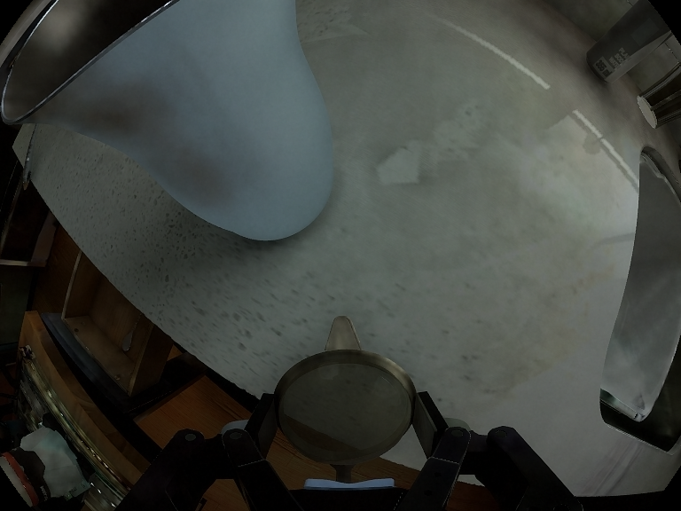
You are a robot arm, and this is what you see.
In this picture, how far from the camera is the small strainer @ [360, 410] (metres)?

0.110 m.

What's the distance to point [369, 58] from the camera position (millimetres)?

188 mm.

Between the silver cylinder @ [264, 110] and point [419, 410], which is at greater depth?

Point [419, 410].

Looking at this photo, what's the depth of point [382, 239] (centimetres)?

17.7 cm.

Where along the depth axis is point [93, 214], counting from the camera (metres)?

0.177 m.

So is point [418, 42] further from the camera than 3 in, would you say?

Yes.

